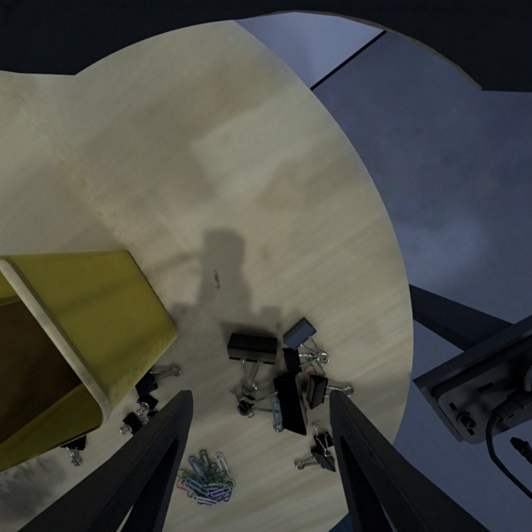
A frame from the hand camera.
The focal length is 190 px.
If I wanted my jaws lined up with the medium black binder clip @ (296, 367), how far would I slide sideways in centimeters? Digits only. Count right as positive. +3.6
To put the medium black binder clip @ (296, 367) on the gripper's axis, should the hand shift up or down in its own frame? down
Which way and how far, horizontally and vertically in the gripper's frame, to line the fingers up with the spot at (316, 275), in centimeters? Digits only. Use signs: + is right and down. [+5.5, -1.8]
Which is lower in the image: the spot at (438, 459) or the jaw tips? the spot at (438, 459)
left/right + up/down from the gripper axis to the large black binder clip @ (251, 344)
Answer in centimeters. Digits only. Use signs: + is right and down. [-1.3, +5.2]
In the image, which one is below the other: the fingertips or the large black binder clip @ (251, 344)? the fingertips
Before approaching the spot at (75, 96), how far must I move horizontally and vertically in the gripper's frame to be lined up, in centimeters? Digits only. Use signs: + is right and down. [-18.1, -18.7]
